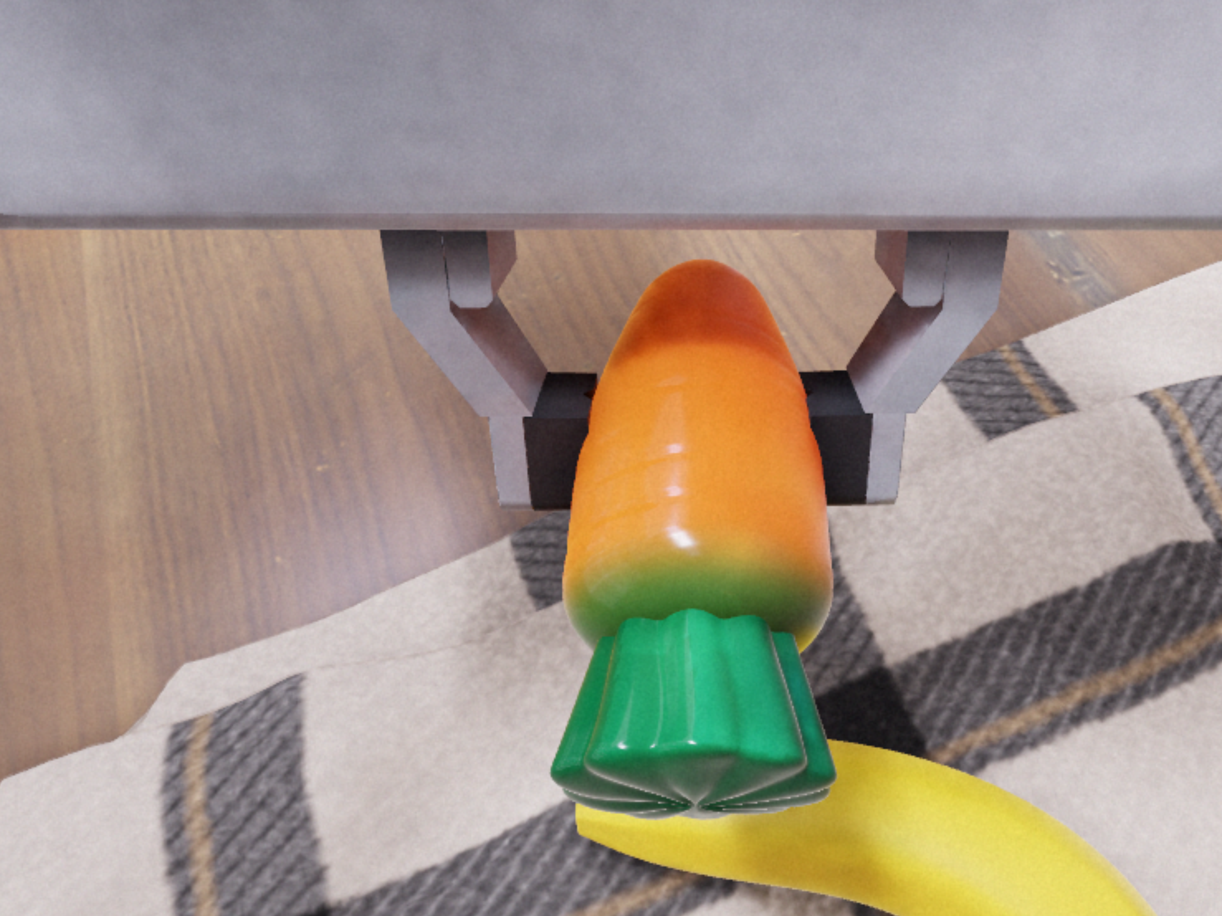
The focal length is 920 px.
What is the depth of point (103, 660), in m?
0.267
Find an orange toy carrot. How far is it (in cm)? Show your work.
Location: (682, 381)
Edges: (692, 259), (692, 818)
Size in pixels = 818 − 259 = 559 px
True size ≈ 8.4 cm
Distance from the camera = focal length × true size ÷ size in pixels = 920 × 8.4 ÷ 559 = 13.8 cm
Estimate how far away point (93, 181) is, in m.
0.109
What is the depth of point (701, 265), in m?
0.153
